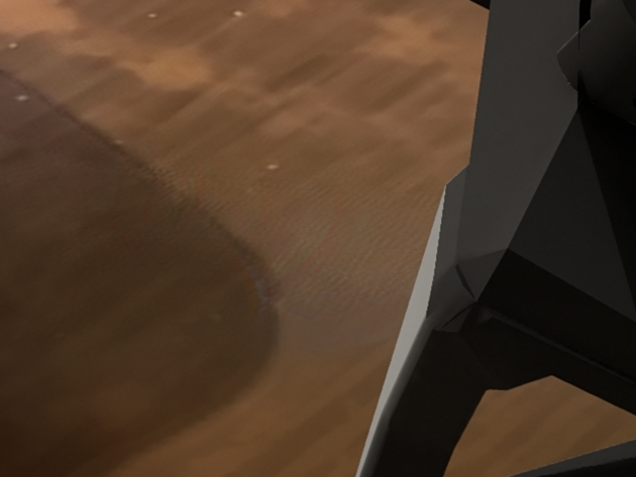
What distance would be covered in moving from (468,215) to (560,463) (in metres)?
0.063

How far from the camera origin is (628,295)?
383mm

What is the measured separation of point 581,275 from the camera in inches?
15.00

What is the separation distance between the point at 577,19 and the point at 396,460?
7.0 centimetres

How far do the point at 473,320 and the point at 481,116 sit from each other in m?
0.027

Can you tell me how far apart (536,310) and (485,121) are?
26mm

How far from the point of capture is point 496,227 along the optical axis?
38.3 centimetres

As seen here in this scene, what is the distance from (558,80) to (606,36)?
0.038 feet

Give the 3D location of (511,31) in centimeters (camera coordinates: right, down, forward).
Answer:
(2.3, -2.4, 40.4)

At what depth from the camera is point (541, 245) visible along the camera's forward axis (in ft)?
1.245

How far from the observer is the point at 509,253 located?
378mm

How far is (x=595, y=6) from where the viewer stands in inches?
15.15

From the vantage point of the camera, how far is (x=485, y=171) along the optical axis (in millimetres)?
391

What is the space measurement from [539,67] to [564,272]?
29 millimetres

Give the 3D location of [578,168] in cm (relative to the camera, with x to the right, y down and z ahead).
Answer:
(2.9, -0.8, 38.5)

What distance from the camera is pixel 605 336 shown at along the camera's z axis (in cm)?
38.5

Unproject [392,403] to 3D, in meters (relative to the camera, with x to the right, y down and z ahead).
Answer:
(0.009, 0.020, 0.420)

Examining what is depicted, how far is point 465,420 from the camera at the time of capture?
16.35 inches
